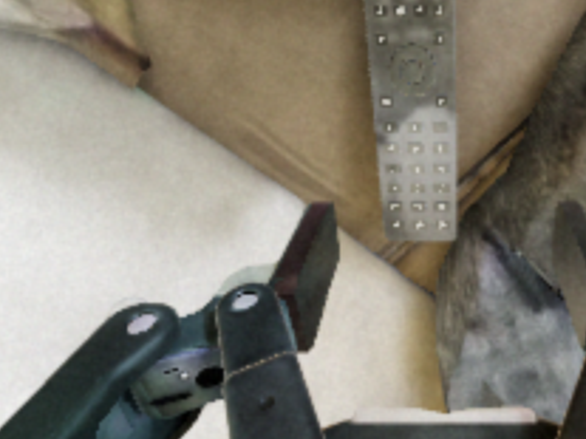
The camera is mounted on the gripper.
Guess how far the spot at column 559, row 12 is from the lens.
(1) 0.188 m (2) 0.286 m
1
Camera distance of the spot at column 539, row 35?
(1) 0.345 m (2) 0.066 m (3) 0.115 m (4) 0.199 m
4
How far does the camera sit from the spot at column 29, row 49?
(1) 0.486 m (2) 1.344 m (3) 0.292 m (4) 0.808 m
3
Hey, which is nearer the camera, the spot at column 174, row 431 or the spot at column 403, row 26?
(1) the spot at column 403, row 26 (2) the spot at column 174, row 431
2
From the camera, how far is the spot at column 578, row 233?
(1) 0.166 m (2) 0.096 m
2
